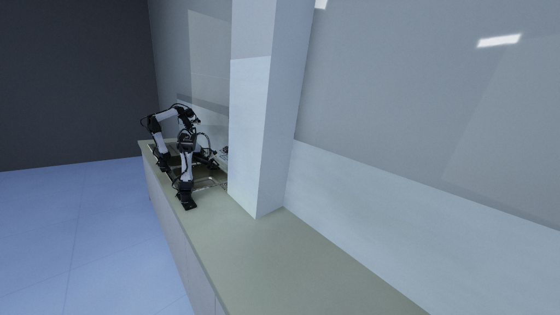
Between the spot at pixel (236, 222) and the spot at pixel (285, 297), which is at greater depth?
the spot at pixel (236, 222)
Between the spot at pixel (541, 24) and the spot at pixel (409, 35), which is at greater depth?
the spot at pixel (409, 35)
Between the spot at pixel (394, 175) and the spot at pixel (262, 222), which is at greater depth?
the spot at pixel (262, 222)
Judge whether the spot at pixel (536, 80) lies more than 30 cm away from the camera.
yes
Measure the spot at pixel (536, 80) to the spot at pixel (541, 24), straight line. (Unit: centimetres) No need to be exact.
13 cm
